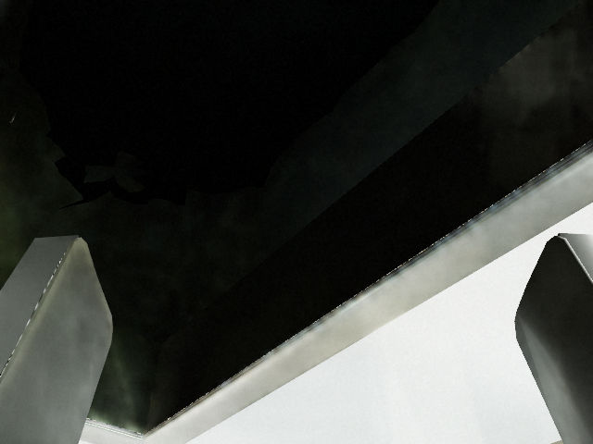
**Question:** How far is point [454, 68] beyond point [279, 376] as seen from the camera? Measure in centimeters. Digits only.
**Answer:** 14.0

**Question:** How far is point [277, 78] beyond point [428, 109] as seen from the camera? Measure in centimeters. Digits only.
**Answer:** 10.2

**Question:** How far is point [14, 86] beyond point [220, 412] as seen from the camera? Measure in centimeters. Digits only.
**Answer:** 19.3

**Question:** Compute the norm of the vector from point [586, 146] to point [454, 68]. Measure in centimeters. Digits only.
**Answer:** 23.4

